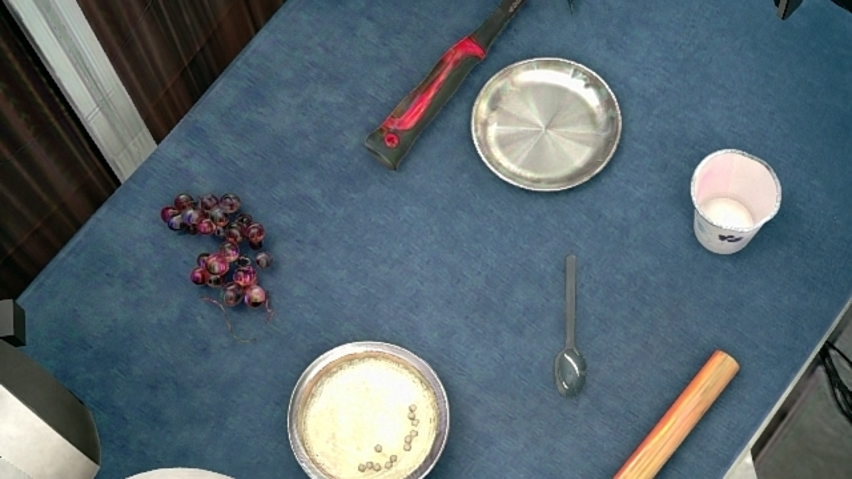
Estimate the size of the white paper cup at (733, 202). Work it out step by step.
Physical span ≈ 7.4 cm
Edge pixels: (696, 167), (759, 228)
Span in the image = √((759 − 696)² + (228 − 167)²) = 88 px
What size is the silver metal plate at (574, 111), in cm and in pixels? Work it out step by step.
Physical span ≈ 13.9 cm
Edge pixels: (471, 124), (621, 124)
Span in the image = 621 − 471 = 150 px
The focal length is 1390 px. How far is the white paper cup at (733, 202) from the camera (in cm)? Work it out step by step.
Depth = focal length × physical span / span in the image = 1390 × 7.4 / 88 = 116.9 cm
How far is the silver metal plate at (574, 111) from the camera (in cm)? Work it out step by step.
Depth = focal length × physical span / span in the image = 1390 × 13.9 / 150 = 128.8 cm
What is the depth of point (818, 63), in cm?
131.1
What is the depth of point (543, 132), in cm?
130.1
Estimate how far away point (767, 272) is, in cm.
124.0
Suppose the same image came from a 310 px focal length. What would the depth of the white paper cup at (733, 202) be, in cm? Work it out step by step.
Depth = focal length × physical span / span in the image = 310 × 7.4 / 88 = 26.1 cm
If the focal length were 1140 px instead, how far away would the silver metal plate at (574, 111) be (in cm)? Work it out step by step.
Depth = focal length × physical span / span in the image = 1140 × 13.9 / 150 = 105.6 cm
